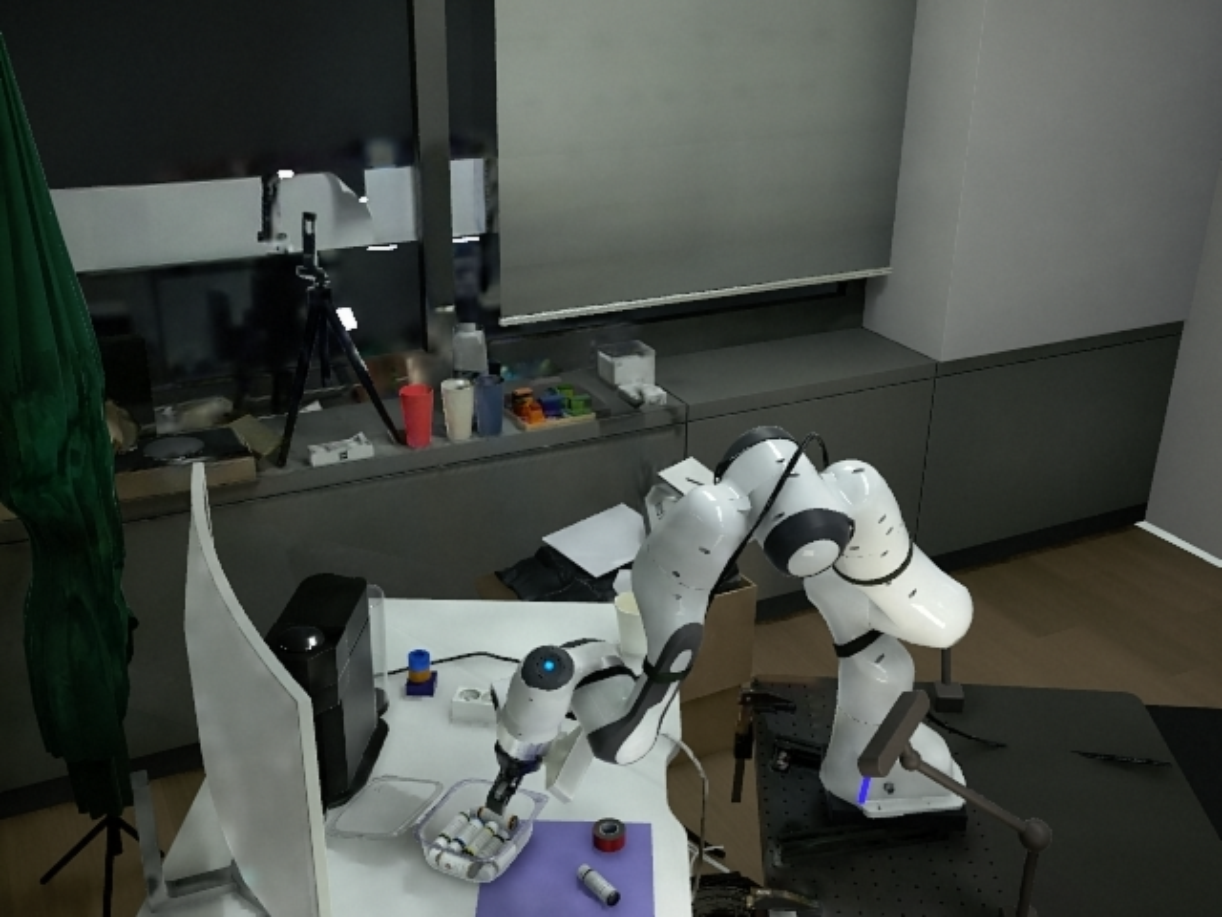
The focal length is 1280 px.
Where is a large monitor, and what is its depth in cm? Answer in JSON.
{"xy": [291, 881], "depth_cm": 157.9}
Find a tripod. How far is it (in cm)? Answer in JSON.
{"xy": [317, 321], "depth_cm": 319.2}
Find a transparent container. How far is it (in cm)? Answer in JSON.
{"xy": [382, 807], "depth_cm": 203.0}
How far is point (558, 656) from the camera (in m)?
1.737
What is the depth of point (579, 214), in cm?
357.1
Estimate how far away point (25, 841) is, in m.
3.087
